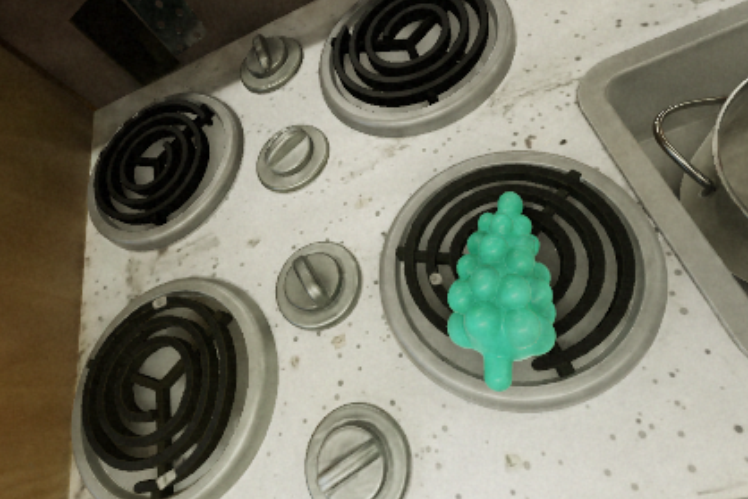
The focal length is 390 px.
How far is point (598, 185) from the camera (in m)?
0.189
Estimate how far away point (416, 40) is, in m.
0.259
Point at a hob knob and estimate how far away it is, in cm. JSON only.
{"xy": [323, 288], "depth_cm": 20.7}
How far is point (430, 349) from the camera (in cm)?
18.5
